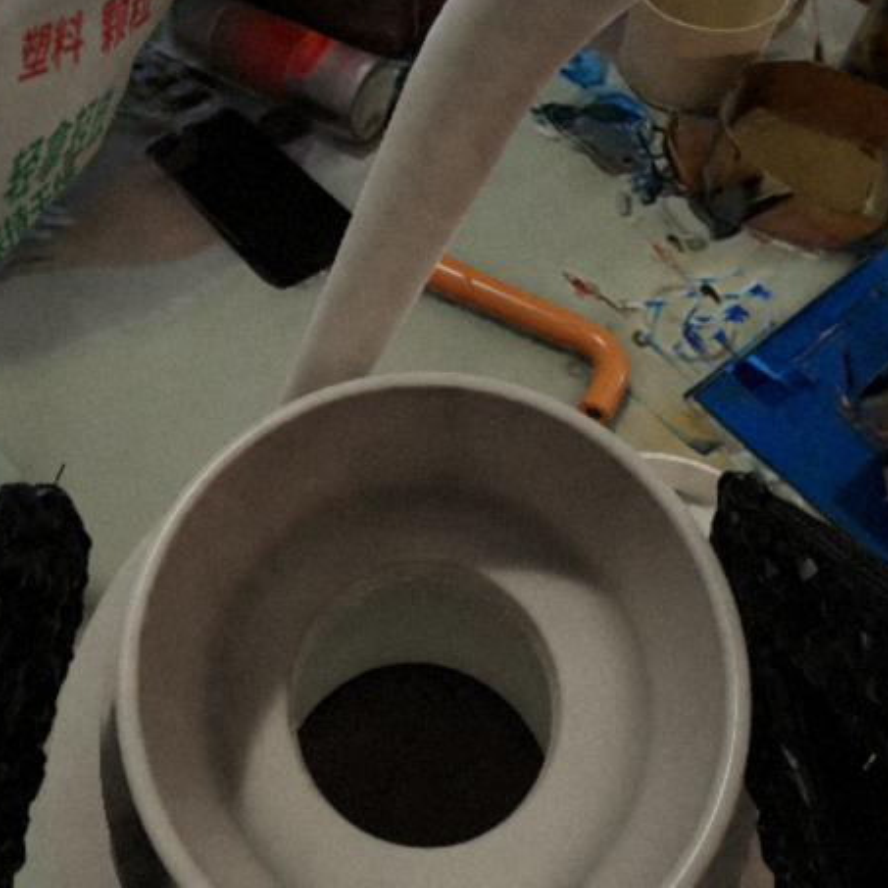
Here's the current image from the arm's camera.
### Does the orange handle at (608,385) sit on the left-hand side of the gripper in this picture? (Y/N)
N

### Does the spot at pixel (553,430) sit on the left-hand side of the gripper in this picture? (Y/N)
N

### Does the spot at pixel (412,616) sit on the left-hand side of the gripper in this picture? (Y/N)
N

### How much reach is still needed along the approach axis to get level with the spot at pixel (412,616)?
~0.149 meters

